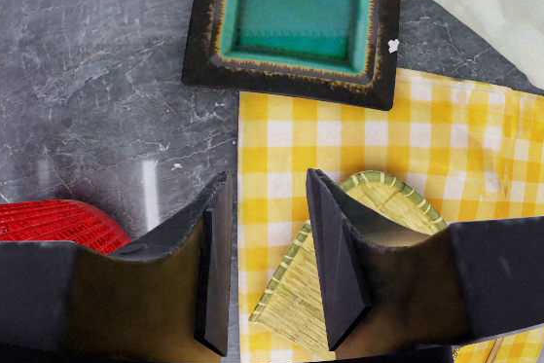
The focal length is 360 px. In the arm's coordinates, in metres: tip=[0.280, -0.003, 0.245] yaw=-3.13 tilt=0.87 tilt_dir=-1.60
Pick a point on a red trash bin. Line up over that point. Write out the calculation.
Red trash bin: at (54, 213)
Where the gripper would land: (262, 146)
Error right in the picture ≈ -0.183 m
Error up in the picture ≈ -0.039 m
Picture right, in the arm's axes = (cos(yaw), sin(yaw)) = (cos(-3.13), sin(-3.13)) = (-1.000, -0.012)
Picture up, in the arm's axes = (-sin(yaw), cos(yaw)) = (0.012, -1.000)
Move = error right * picture right + error up * picture up = -0.183 * (-1.000, -0.012) + (-0.039) * (0.012, -1.000) = (0.183, 0.041) m
New position = tip + move = (0.280, -0.003) + (0.183, 0.041) = (0.463, 0.038) m
Length of the move = sqrt(0.183^2 + 0.041^2) = 0.188 m
Lined up already (within 0.02 m)? 0.188 >= 0.02, so no
